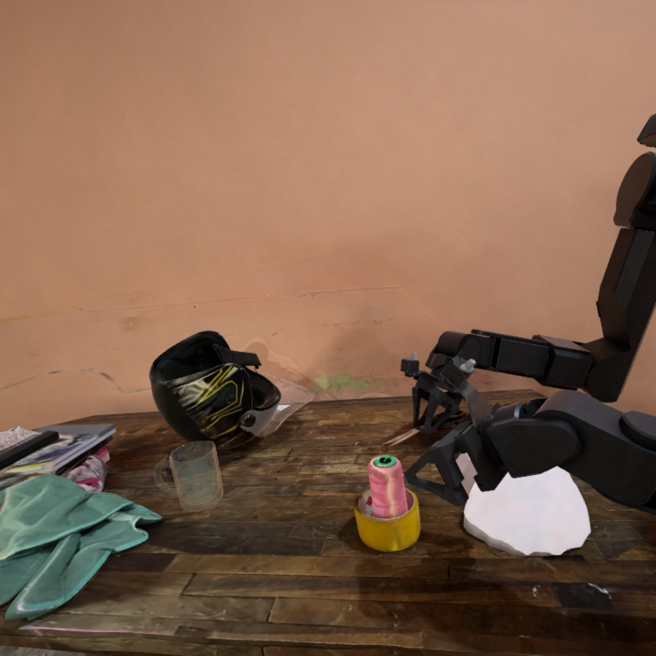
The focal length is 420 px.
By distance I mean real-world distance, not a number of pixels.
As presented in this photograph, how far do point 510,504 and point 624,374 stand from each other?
0.44 m

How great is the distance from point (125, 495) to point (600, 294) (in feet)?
3.37

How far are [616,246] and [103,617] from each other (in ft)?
3.41

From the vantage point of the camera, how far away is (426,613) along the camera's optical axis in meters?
0.48

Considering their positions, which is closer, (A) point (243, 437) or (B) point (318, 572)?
(B) point (318, 572)

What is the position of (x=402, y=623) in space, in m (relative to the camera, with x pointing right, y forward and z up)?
(0.083, 0.473, -0.331)

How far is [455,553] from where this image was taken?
56.3 cm

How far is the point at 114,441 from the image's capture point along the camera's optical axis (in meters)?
1.10

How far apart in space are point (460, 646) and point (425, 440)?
0.46 m

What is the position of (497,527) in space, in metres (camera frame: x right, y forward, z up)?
(0.230, 0.575, -0.271)

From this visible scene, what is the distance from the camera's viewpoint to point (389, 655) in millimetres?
453

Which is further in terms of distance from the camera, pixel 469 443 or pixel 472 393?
pixel 472 393

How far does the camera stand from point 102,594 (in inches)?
22.78

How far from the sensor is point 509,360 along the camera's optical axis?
0.84 meters

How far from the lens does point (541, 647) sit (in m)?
0.43

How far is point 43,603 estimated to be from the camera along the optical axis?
0.54 metres

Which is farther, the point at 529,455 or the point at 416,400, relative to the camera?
the point at 416,400
